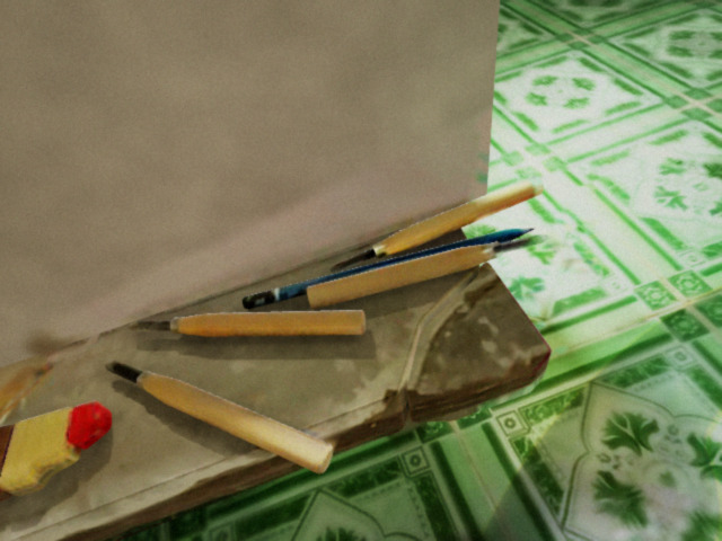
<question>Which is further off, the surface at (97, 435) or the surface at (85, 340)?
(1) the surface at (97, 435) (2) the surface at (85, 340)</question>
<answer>(2) the surface at (85, 340)</answer>
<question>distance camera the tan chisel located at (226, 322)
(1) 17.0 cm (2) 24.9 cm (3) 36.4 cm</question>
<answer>(2) 24.9 cm</answer>
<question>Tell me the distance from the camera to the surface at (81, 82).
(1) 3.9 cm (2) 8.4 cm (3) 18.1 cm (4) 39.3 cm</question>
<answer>(3) 18.1 cm</answer>
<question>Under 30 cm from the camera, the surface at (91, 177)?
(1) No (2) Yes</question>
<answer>(2) Yes</answer>
